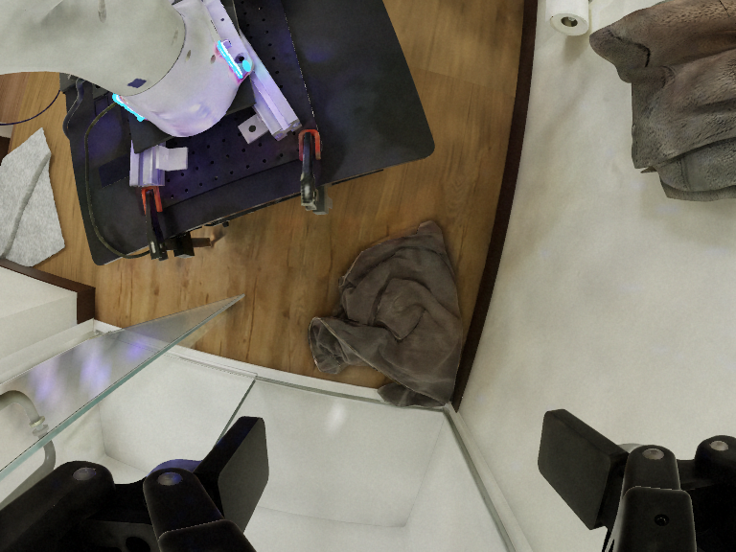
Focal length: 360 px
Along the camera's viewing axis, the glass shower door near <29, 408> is 33.4 centimetres out.
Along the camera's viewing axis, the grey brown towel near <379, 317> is 119.4 centimetres out.
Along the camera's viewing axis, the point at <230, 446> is 7.7 centimetres out.
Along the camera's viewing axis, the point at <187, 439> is 135.1 centimetres out.
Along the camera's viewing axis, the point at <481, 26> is 114.7 centimetres out.
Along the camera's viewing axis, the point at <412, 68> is 117.0 centimetres out.
